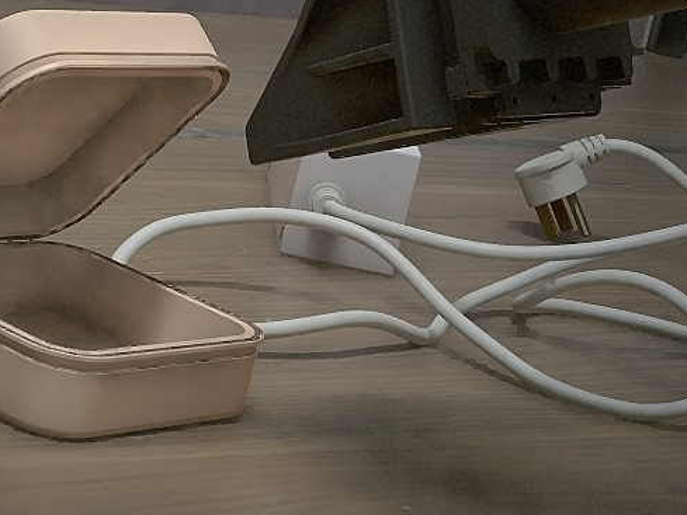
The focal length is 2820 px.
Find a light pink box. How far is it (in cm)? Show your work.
Position in the image: (131, 361)
Edge pixels: (18, 12), (73, 437)
Size in pixels = √((73 − 18)² + (437 − 12)²) = 429 px
True size ≈ 12.5 cm
Distance from the camera = focal length × true size ÷ size in pixels = 2820 × 12.5 ÷ 429 = 82.2 cm
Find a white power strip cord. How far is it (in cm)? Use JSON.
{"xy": [354, 223], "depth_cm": 105.8}
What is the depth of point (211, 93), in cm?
89.2
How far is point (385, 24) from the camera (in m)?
0.804
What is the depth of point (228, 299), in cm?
101.5
